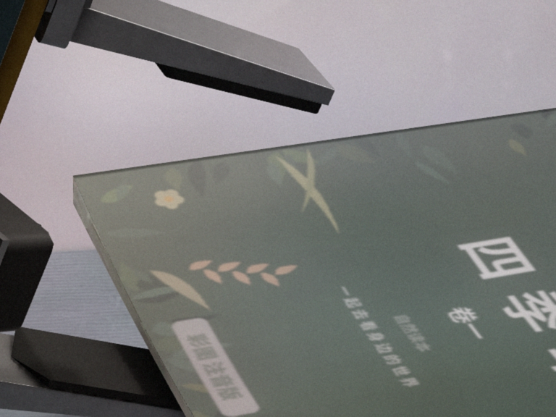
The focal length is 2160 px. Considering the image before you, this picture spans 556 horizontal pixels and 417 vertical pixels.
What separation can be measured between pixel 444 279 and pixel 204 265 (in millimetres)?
63

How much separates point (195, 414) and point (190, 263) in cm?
6.3

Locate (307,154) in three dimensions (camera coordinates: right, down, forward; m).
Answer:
(0.008, -0.015, 0.602)

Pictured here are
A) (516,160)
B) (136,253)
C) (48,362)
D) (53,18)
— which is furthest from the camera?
(516,160)

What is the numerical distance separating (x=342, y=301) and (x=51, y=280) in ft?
0.47

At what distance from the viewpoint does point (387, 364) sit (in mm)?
529

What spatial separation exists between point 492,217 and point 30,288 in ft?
0.57

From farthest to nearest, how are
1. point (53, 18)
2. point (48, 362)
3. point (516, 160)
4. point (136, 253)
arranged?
point (516, 160) > point (136, 253) > point (48, 362) > point (53, 18)

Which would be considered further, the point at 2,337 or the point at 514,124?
the point at 514,124

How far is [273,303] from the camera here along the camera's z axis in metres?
0.55

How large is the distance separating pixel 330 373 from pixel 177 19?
0.10 meters

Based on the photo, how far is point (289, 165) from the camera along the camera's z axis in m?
0.60

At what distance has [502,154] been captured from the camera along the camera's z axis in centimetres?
61.2

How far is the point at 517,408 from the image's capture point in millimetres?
513

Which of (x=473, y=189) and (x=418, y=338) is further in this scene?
(x=473, y=189)

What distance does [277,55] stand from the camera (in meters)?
0.51

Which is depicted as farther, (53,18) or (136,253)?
(136,253)

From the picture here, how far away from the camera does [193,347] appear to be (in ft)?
1.74

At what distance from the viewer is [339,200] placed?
0.59 metres

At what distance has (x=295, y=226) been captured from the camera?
0.58m

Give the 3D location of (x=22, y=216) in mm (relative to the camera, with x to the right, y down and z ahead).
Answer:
(-54, 2, 456)

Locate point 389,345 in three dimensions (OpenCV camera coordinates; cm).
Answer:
(2.8, 3.4, 53.6)

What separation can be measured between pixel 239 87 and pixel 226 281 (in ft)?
0.26
